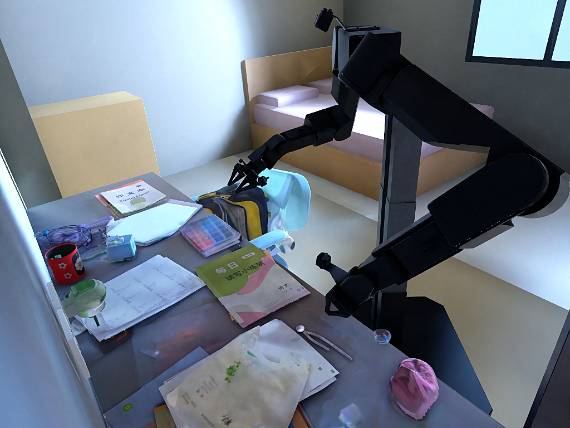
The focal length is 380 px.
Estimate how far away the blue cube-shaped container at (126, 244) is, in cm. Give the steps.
Real span ≈ 9.3 cm
Opposite edges: (105, 250), (135, 245)
Span in the image = √((135 − 105)² + (250 − 245)²) = 30 px
Depth = focal length × real span ÷ span in the image = 380 × 9.3 ÷ 30 = 117.8 cm
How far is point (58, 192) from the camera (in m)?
1.88
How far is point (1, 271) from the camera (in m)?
0.29
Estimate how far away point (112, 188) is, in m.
1.73
